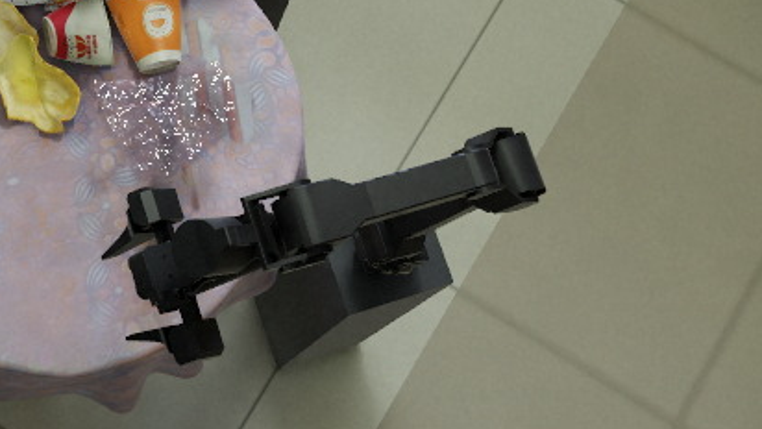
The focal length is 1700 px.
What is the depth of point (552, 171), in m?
2.916
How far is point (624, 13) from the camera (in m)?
2.998
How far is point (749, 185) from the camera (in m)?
2.907
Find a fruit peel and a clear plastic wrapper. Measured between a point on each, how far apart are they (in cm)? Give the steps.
Fruit peel: pixel (36, 91), depth ~ 215.6 cm
Clear plastic wrapper: pixel (148, 124), depth ~ 214.8 cm
Offset across the image ~ 14.9 cm
Depth offset = 215.6 - 214.8 = 0.8 cm
Total distance = sqrt(offset across the image**2 + depth offset**2) = sqrt(14.9**2 + 0.8**2) = 14.9 cm
